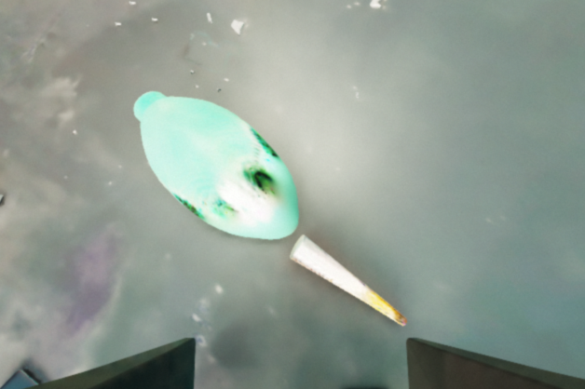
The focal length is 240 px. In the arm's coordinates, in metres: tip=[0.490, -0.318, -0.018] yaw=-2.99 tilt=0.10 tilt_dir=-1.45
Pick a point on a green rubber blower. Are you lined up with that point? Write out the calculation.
Green rubber blower: at (239, 197)
Where the gripper would land: (288, 286)
Offset right in the picture ~ -0.022 m
Offset up in the picture ~ 0.047 m
Picture right, in the arm's axes = (cos(yaw), sin(yaw)) = (cos(-2.99), sin(-2.99)) = (-0.989, -0.151)
Picture up, in the arm's axes = (-sin(yaw), cos(yaw)) = (0.151, -0.989)
Move = offset right * picture right + offset up * picture up = -0.022 * (-0.989, -0.151) + 0.047 * (0.151, -0.989) = (0.029, -0.043) m
Target = tip + move = (0.490, -0.318) + (0.029, -0.043) = (0.519, -0.361) m
Distance to move = sqrt(0.029**2 + (-0.043)**2) = 0.052 m
Lined up (within 0.02 m)? 0.052 >= 0.02, so no
